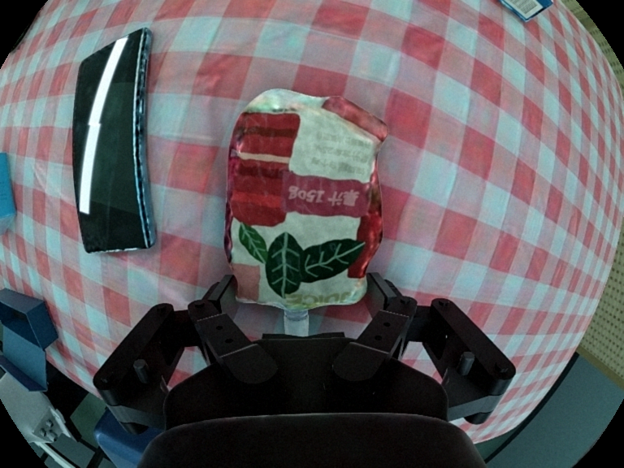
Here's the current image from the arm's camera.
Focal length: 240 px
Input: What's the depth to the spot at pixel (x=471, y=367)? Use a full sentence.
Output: The z-distance from the camera to the spot at pixel (x=471, y=367) is 6.2 cm.
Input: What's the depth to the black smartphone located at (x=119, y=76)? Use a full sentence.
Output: The z-distance from the camera to the black smartphone located at (x=119, y=76) is 10.4 cm.
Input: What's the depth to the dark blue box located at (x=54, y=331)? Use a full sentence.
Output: The z-distance from the camera to the dark blue box located at (x=54, y=331) is 15.0 cm.
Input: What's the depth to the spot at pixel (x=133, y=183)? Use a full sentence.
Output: The z-distance from the camera to the spot at pixel (x=133, y=183) is 12.3 cm.
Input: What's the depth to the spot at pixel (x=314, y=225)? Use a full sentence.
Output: The z-distance from the camera to the spot at pixel (x=314, y=225) is 11.8 cm.
